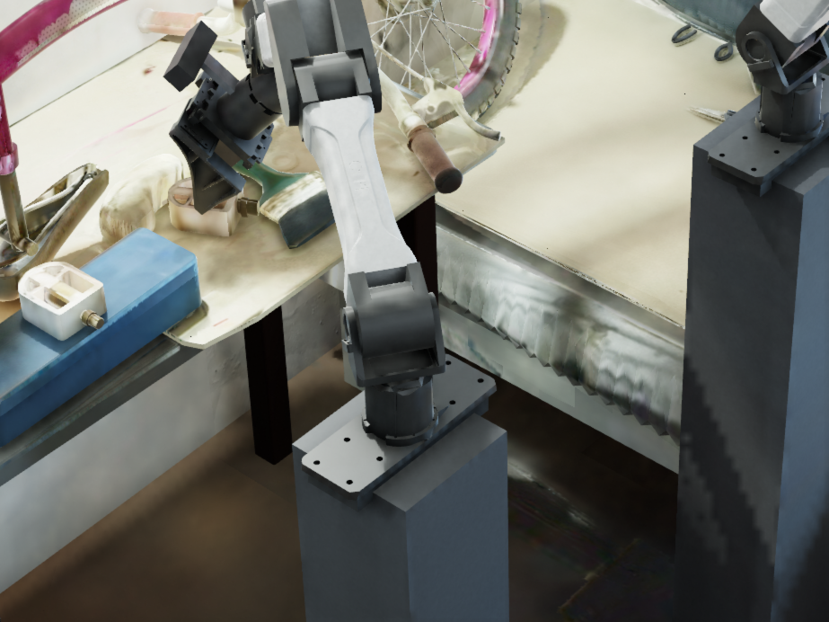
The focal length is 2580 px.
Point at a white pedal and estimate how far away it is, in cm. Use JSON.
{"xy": [53, 302], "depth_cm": 264.9}
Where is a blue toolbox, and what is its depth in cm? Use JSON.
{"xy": [10, 393], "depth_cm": 257.7}
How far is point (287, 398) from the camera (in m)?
3.553
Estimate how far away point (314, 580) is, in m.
2.461
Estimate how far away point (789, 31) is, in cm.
258.9
